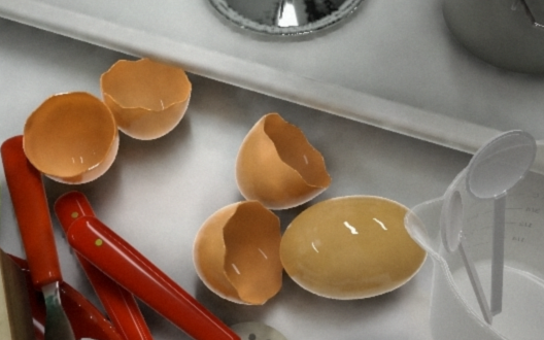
what depth is the orange egg shell near (263, 166) at
A. 31.0 cm
B. 15.3 cm

A

Which one is more distant from the lens: the eggshell near (62, 154) or the red-handled utensil near (79, 234)?
A. the red-handled utensil
B. the eggshell

B

From the orange egg shell near (263, 166), how far is the eggshell near (62, 154)?
A. 24.3 cm
B. 11.3 cm
C. 111.7 cm
D. 52.1 cm

B

If I drew a straight line from the red-handled utensil near (79, 234) to pixel (312, 177), how long would it be?
A. 4.0 cm
B. 6.7 cm
C. 11.3 cm

C

What's the length of the vector from pixel (334, 7) to pixel (284, 75)?
A. 7.6 cm
B. 13.4 cm
C. 4.3 cm

A

Distance from camera to pixel (374, 211): does it exceed 20 cm?
A. Yes
B. No

A

In this picture, how far from the camera is pixel (334, 7)?
A. 40.0 cm
B. 18.4 cm
C. 86.9 cm

A

how far away is pixel (284, 75) from the camera in this shot
A. 22.1 cm
B. 54.3 cm
C. 34.6 cm

C

